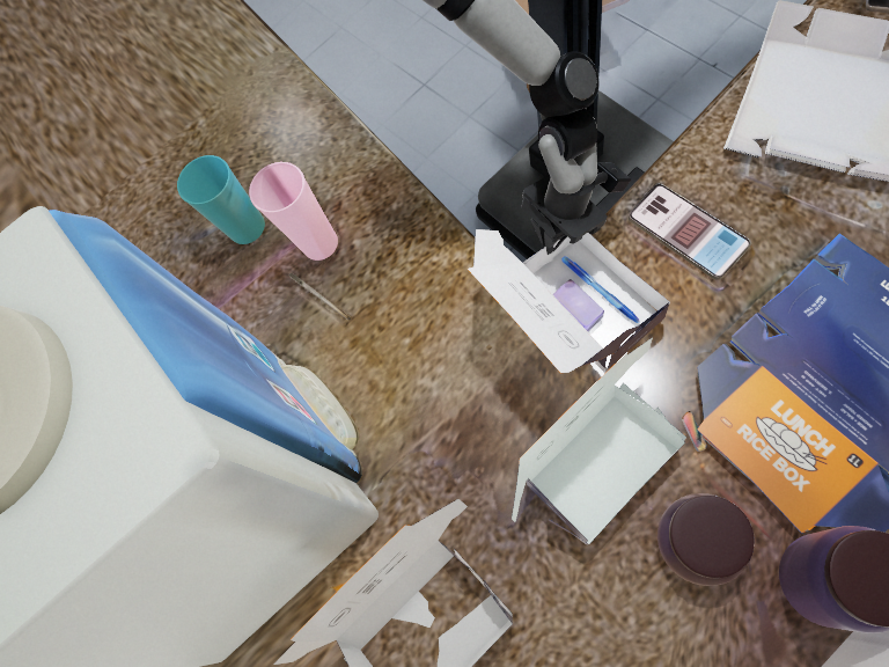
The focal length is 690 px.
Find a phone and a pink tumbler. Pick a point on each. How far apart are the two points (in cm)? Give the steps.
Phone: at (660, 214), depth ≈ 103.8 cm
Pink tumbler: at (272, 183), depth ≈ 101.8 cm
Difference in the image plane ≈ 57.8 cm
Depth difference = 103.8 - 101.8 = 2.0 cm
Straight-line distance = √(difference in the image plane² + depth difference²) = √(57.8² + 2.0²) = 57.8 cm
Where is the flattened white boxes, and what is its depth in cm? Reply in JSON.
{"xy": [836, 99], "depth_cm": 105.5}
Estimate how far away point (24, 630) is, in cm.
51.3
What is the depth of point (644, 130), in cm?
186.0
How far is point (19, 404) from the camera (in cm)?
56.2
